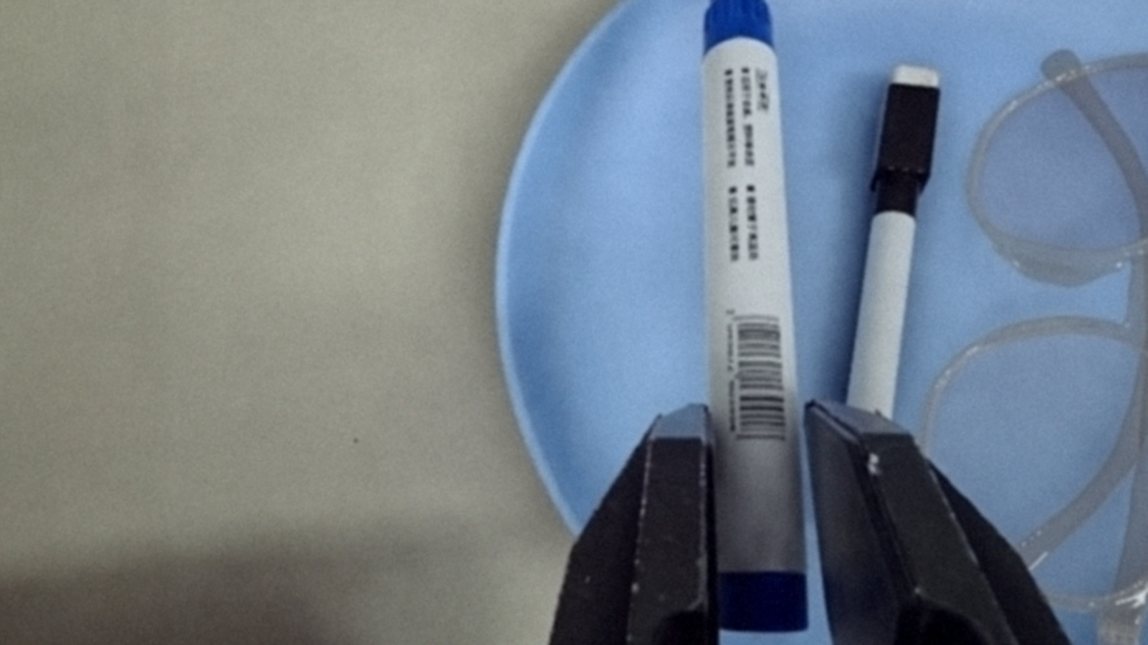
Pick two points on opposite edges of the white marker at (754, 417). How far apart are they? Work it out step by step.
Physical size: about 9.4 cm
Edge pixels: (734, 39), (766, 633)
Size in pixels = sqrt((766 - 734)^2 + (633 - 39)^2) = 595 px
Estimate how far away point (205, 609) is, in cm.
15.6
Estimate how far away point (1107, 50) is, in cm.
17.7
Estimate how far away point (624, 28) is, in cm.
17.0
